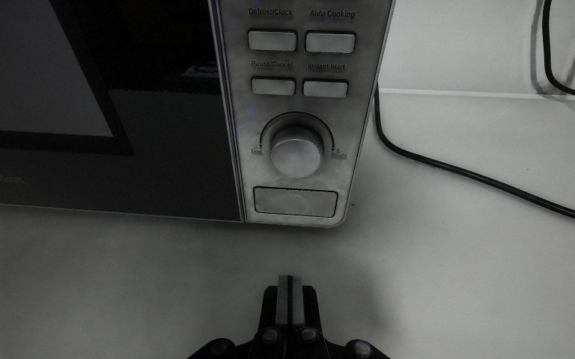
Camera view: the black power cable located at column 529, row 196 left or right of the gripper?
right
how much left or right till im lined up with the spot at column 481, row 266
right 5.7 inches
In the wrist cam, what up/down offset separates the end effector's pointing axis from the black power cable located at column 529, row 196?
up 0.8 inches
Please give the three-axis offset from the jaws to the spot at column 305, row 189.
right 0.5 inches, up 1.7 inches and forward 2.2 inches
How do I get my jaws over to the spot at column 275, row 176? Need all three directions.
left 0.3 inches, up 2.1 inches and forward 2.0 inches
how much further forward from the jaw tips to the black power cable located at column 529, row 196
4.4 inches
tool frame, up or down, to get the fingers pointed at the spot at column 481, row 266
down
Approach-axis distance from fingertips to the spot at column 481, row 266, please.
2.1 inches
